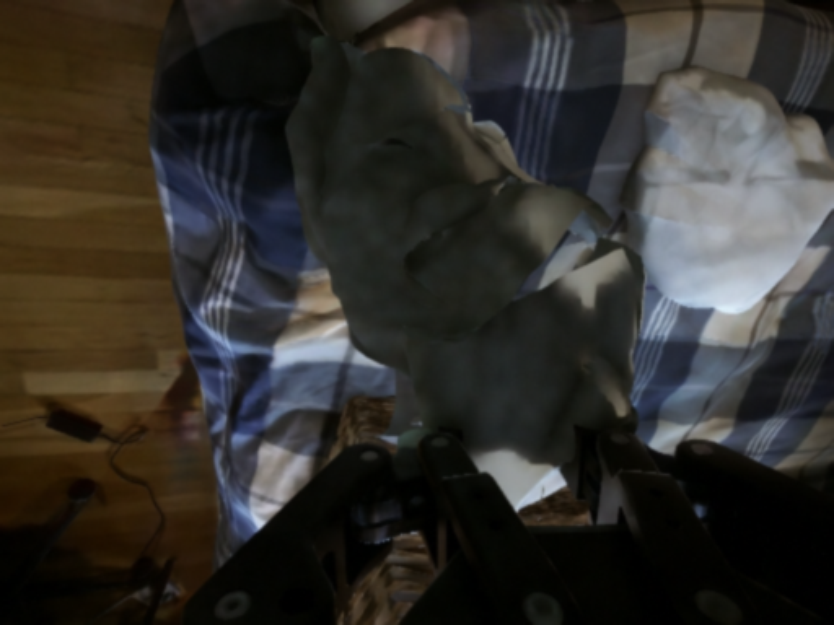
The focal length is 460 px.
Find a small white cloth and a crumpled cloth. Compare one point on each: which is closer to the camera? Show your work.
Small white cloth: pixel (702, 210), depth ≈ 42.6 cm
Crumpled cloth: pixel (456, 207), depth ≈ 15.7 cm
Depths: 15.7 < 42.6
Answer: crumpled cloth
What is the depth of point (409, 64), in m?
0.228
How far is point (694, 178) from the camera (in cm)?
41.5
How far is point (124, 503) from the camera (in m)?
1.323
